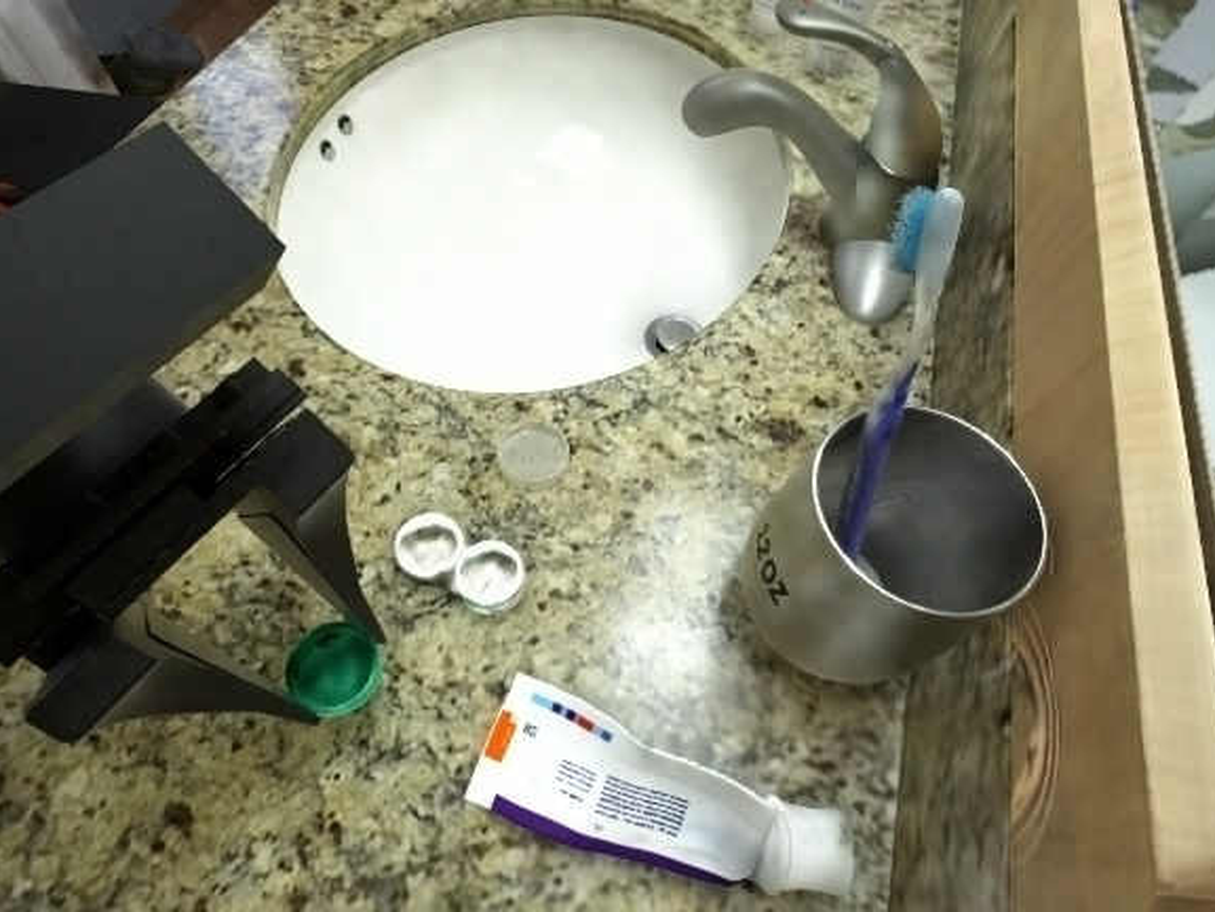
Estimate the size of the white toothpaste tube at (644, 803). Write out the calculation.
Actual span: about 12.3 cm
Edge pixels: (489, 735), (788, 868)
Span in the image = sqrt((788 - 489)^2 + (868 - 735)^2) = 327 px
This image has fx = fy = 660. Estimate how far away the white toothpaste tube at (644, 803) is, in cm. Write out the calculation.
Distance = focal length * actual span / span in the image = 660 * 12.3 / 327 = 24.8 cm
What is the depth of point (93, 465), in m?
0.152
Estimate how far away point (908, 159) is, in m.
0.376
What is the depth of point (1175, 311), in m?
0.222
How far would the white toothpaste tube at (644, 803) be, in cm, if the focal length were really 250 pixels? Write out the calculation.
Distance = focal length * actual span / span in the image = 250 * 12.3 / 327 = 9.4 cm
